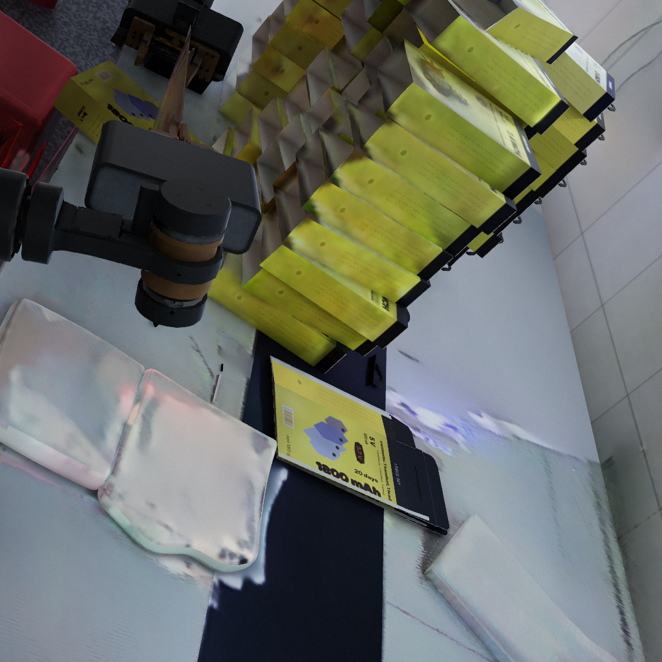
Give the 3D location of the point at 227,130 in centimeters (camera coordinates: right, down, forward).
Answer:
(-14.4, -27.9, 143.8)

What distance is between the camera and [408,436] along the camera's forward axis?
1274 mm

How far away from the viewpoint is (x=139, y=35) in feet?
4.108

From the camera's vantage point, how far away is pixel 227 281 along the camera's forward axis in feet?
3.932

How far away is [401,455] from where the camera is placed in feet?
4.047

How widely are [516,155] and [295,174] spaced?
256 millimetres

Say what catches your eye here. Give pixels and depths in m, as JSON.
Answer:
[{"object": "white pack", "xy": [521, 609], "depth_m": 1.186}, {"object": "flat yellow box", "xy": [344, 444], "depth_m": 1.172}]

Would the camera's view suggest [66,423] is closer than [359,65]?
Yes

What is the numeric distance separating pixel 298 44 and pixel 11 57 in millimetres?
599

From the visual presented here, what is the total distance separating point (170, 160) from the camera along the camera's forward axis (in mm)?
880

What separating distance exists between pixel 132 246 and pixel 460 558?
2.060 feet

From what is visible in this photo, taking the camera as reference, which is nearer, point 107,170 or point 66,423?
point 107,170

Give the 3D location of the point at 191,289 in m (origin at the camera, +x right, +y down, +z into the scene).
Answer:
(-0.098, -0.029, 0.727)

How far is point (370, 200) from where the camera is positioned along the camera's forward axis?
111.3cm

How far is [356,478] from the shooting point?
1146mm

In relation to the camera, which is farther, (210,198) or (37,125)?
(37,125)

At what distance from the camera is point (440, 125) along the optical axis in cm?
106.6

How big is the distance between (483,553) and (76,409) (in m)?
0.532
